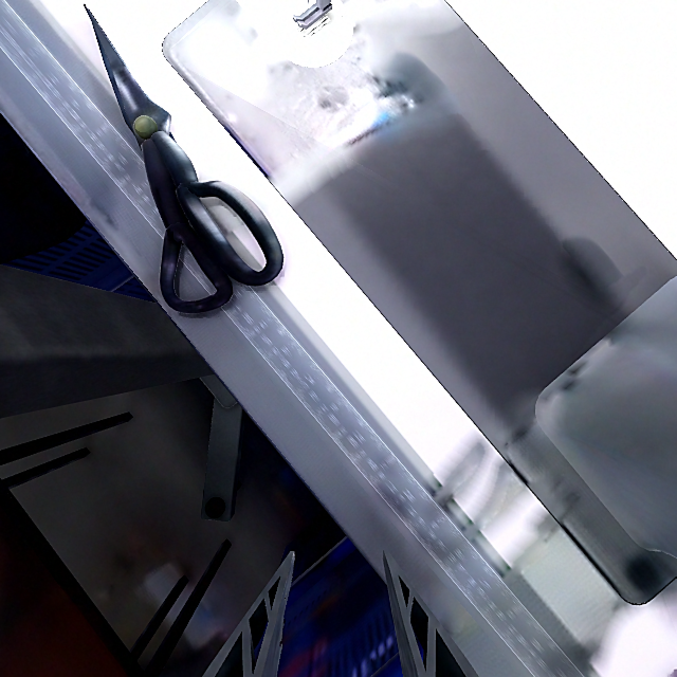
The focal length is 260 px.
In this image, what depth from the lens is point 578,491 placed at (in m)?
0.173

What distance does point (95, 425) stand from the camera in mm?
763

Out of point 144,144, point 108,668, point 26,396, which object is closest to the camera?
point 144,144

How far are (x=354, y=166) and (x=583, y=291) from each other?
0.598 feet

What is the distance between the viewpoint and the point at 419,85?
0.608 ft

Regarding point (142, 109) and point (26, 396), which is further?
point (26, 396)

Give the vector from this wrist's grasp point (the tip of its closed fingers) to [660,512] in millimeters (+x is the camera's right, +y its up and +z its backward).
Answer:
(175, -12, -42)

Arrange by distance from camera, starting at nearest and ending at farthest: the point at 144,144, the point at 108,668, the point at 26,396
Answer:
the point at 144,144
the point at 26,396
the point at 108,668

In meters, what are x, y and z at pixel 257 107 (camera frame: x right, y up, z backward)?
(-0.058, 0.167, -0.185)

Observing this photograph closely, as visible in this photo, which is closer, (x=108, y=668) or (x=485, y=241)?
(x=485, y=241)

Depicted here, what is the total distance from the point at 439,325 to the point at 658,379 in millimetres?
115

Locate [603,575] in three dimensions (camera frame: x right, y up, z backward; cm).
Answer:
(17.7, -15.8, -17.1)

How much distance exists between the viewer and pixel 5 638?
0.473 m

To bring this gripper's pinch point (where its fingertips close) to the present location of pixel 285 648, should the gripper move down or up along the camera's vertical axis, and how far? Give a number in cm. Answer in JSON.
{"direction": "down", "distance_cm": 50.8}

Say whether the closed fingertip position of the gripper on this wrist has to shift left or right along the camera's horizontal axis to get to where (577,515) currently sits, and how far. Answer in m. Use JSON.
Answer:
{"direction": "right", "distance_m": 0.160}

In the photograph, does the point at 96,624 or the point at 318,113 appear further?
the point at 96,624

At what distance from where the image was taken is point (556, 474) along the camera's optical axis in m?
0.174

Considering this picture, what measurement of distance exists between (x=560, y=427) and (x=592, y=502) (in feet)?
0.194

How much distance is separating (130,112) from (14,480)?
40.61 inches

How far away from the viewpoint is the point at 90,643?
472 millimetres

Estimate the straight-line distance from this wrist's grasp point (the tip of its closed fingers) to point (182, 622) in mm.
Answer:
873

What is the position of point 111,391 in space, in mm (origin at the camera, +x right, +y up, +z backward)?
(-307, -72, -348)

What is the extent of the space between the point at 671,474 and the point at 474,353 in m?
0.097

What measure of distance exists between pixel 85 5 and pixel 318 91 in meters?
0.173

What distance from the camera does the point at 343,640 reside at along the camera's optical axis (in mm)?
419

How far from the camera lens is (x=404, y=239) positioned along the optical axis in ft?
0.594

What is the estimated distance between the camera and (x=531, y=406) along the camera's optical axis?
17.6 cm
